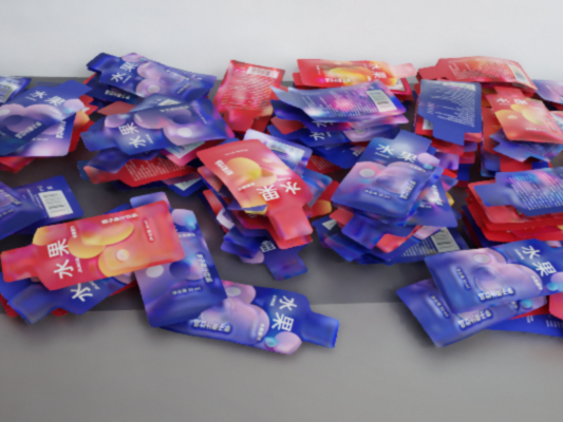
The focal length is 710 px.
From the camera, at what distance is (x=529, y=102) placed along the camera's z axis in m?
0.781

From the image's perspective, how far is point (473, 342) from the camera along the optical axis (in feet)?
1.860

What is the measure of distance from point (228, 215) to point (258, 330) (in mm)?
122

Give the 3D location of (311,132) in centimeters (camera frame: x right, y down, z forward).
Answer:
(3.0, -8.0, 72.0)

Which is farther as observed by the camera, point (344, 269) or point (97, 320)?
point (344, 269)

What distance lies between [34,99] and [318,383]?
0.417 m

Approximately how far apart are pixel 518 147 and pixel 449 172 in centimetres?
8.1

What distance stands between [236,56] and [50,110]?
25.4cm

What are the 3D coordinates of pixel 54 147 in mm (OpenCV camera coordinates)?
(-216, -61, 681)

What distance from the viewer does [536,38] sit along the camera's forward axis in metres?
0.900

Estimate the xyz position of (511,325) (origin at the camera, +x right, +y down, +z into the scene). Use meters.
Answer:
(0.189, 0.094, 0.577)

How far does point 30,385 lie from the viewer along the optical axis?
1.658 ft

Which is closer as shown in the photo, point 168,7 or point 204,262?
point 204,262

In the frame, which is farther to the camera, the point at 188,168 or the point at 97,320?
the point at 188,168

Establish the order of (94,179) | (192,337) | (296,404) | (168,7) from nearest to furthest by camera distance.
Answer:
(296,404) < (192,337) < (94,179) < (168,7)

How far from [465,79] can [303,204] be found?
0.330 meters

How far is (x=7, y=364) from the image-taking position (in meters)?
0.518

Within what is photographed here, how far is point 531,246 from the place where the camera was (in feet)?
2.011

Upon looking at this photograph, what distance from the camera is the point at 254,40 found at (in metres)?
0.862

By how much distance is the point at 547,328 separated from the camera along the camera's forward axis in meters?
0.578

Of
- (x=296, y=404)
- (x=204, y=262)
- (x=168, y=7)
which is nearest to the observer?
(x=296, y=404)

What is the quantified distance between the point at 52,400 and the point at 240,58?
506mm

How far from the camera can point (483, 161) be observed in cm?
72.8
